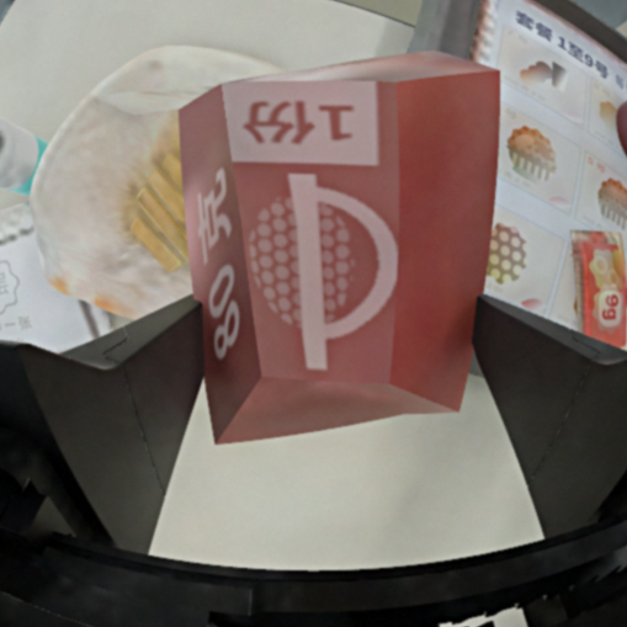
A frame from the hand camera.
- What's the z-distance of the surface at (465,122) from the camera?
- 8.9 centimetres
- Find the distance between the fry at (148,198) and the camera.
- 17.2 centimetres
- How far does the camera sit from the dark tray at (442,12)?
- 18.9 centimetres
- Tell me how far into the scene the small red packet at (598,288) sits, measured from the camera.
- 21.5 centimetres
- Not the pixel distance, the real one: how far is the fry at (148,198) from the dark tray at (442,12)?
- 21.5 centimetres
